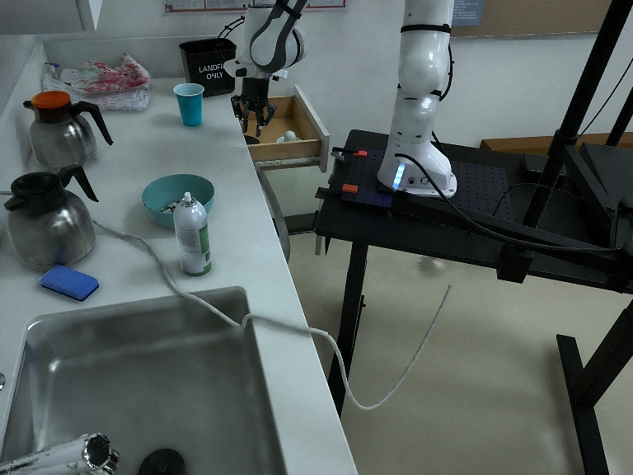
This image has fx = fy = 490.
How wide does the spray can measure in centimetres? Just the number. 6.5
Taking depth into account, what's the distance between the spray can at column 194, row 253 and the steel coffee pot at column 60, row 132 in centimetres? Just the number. 58.9
